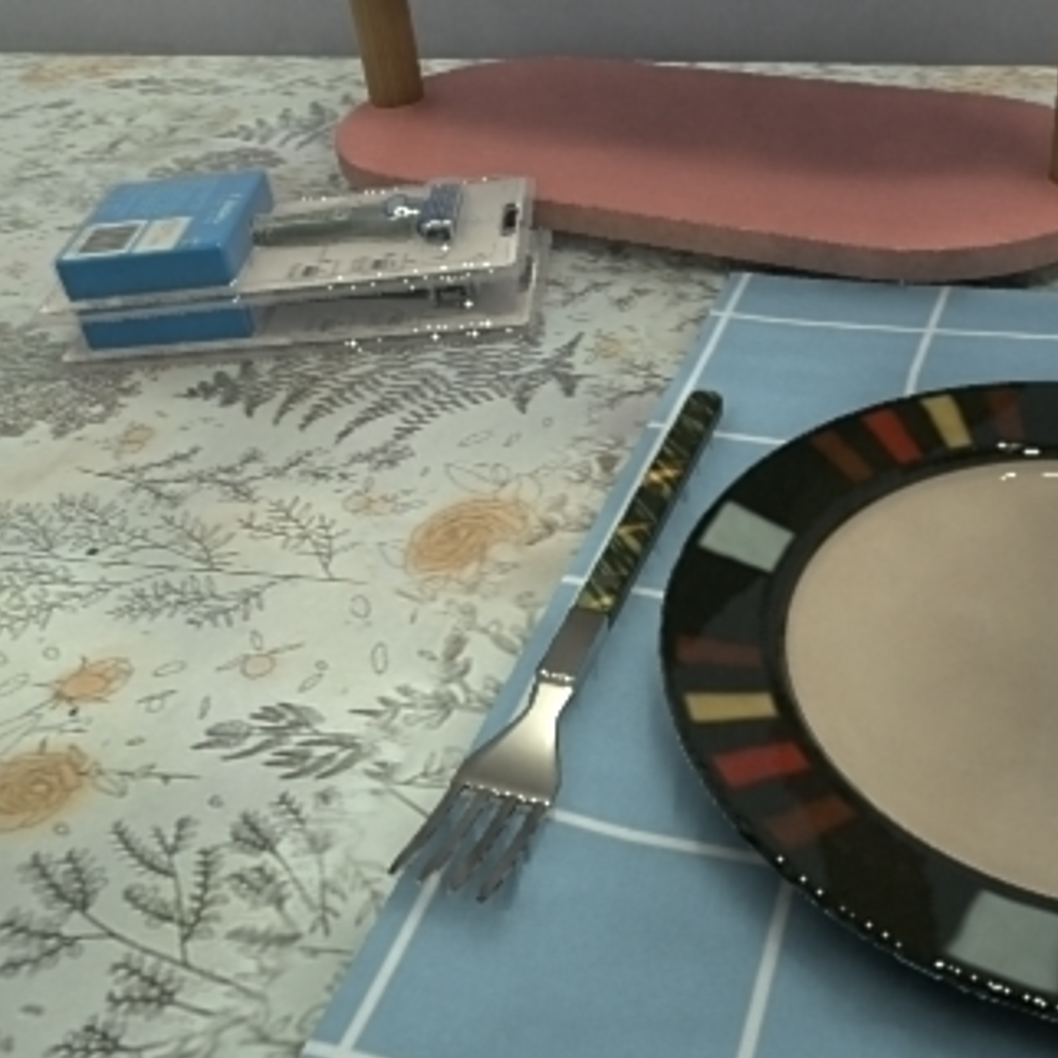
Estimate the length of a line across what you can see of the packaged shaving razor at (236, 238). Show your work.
Real size ~ 19.1 cm
Edges: (53, 257), (532, 208)
Size in pixels = sqrt((532 - 53)**2 + (257 - 208)**2) = 481 px
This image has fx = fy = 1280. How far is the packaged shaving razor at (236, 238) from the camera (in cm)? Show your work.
Distance = focal length * real size / size in pixels = 1280 * 19.1 / 481 = 50.8 cm
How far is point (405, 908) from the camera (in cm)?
28.5
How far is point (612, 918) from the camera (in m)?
0.280
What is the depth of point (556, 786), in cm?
30.6
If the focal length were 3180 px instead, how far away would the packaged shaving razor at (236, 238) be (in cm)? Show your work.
Distance = focal length * real size / size in pixels = 3180 * 19.1 / 481 = 126.3 cm
